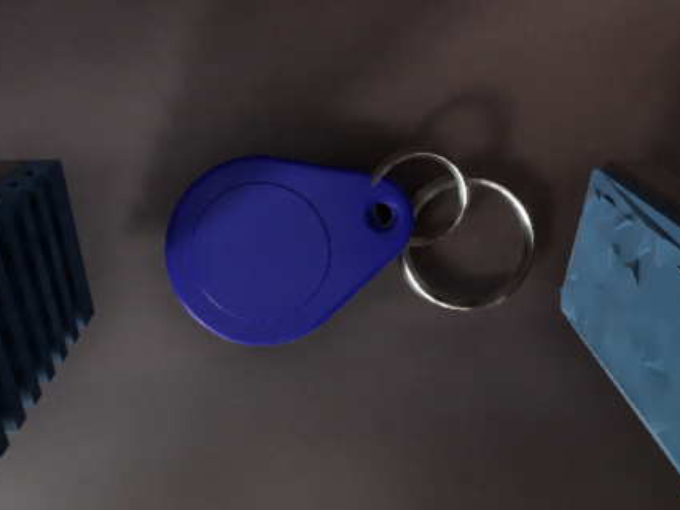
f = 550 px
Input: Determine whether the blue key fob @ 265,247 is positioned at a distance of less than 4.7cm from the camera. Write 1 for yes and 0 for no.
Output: 0
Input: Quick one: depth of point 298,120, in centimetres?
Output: 8.9cm
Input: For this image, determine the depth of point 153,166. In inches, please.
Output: 3.5in
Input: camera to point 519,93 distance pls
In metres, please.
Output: 0.090m
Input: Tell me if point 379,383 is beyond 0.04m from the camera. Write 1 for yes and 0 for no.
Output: 1
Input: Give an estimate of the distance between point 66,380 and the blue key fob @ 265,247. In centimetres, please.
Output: 4.2cm
